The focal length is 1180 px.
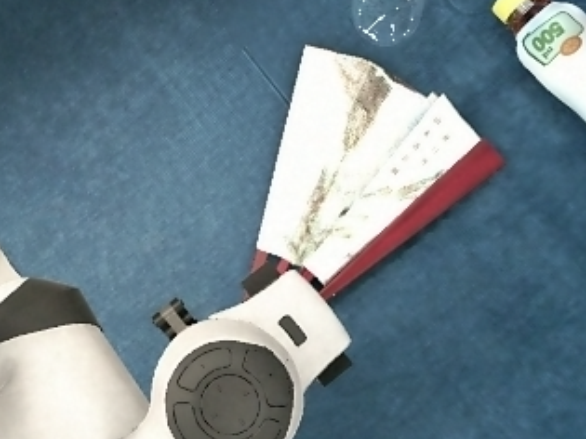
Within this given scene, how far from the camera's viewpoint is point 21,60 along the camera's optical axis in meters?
1.100

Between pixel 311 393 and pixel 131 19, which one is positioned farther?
pixel 131 19

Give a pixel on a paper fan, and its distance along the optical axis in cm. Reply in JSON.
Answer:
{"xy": [371, 142], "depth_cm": 107.0}

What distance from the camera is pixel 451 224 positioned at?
1.057 m

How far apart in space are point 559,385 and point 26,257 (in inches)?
18.85

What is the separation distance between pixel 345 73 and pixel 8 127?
31.5 centimetres

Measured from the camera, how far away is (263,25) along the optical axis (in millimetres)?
1097

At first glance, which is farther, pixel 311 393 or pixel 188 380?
pixel 311 393

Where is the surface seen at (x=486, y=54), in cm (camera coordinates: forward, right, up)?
(108.4, 17.0, 14.6)

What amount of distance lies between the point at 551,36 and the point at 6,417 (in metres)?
0.590

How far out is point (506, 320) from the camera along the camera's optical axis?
1040mm

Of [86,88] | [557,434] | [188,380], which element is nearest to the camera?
[188,380]

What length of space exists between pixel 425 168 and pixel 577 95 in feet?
0.450

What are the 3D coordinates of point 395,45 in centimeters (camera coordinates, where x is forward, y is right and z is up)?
(108.8, 9.1, 15.7)

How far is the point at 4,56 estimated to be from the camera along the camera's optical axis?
1101mm

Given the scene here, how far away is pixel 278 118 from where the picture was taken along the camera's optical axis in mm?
1081

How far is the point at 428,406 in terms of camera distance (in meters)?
1.030

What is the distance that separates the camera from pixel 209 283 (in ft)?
3.466
